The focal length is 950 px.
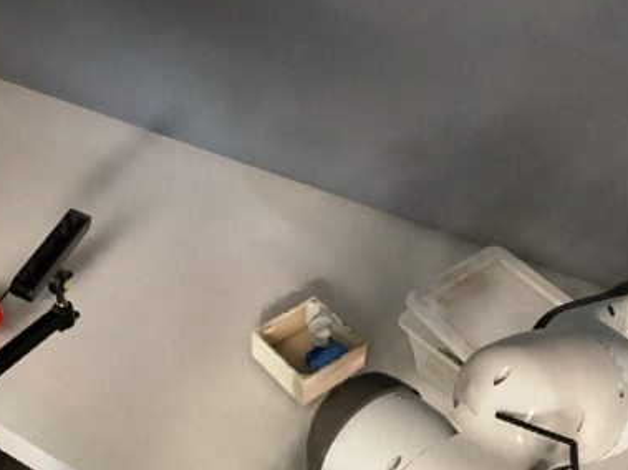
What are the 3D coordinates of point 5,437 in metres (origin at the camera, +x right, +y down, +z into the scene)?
(-0.506, 0.334, 1.533)

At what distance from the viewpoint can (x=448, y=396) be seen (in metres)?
1.527

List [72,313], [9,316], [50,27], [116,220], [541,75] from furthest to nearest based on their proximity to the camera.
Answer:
[50,27] → [116,220] → [9,316] → [541,75] → [72,313]

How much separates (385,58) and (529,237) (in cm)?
40.7

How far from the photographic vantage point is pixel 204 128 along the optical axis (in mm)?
2004

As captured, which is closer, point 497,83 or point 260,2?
point 497,83

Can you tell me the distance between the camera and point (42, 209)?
1921mm

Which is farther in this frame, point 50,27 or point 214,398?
point 50,27

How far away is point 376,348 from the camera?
5.272ft

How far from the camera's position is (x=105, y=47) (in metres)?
2.018

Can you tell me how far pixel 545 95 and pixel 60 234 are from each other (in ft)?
2.550

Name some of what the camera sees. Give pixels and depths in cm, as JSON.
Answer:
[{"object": "wooden box", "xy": [280, 353], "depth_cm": 158.7}]

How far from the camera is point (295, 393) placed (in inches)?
59.57

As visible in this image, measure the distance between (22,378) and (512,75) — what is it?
94.9 cm

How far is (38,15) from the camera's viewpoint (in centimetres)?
207.5

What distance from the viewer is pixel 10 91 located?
7.428 feet

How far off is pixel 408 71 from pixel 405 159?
188 millimetres

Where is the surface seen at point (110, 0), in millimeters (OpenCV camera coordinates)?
(-418, -482, 1920)
